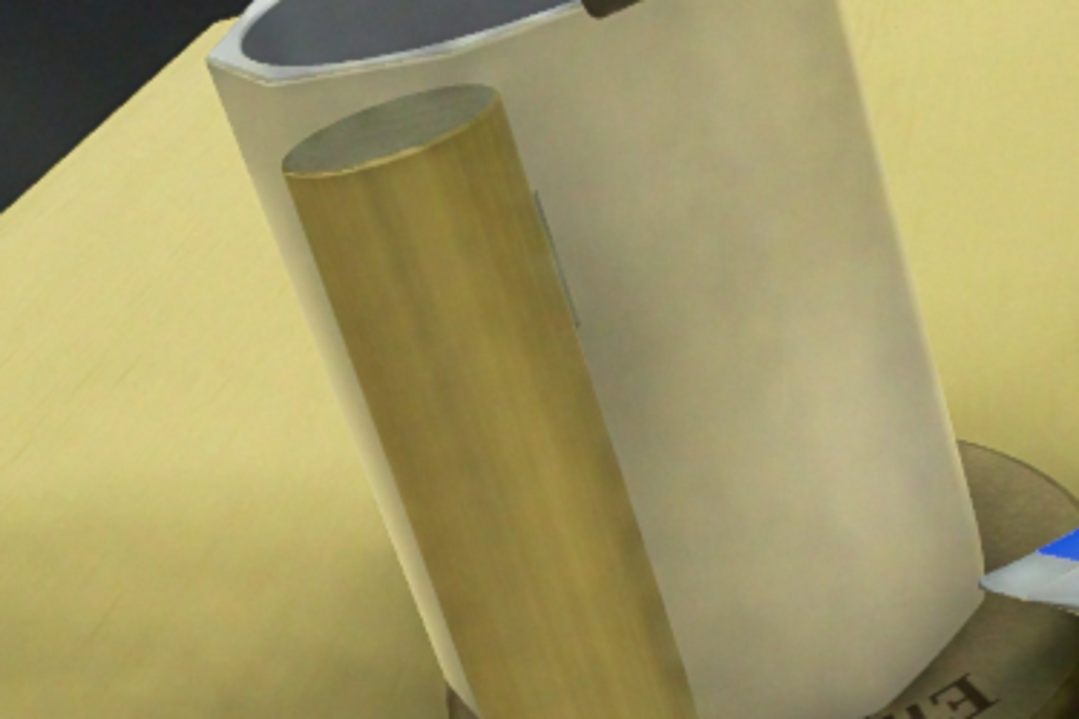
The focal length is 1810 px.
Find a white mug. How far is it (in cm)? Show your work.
Position in the image: (729, 524)
Opposite edges: (357, 449), (903, 237)
Span in pixels = sqrt((903 - 357)^2 + (449 - 237)^2) = 586 px
Actual span ≈ 7.8 cm
Depth = focal length * actual span / span in pixels = 1810 * 7.8 / 586 = 24.1 cm
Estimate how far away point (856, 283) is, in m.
0.23
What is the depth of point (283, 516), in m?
0.36
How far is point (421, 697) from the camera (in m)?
0.29
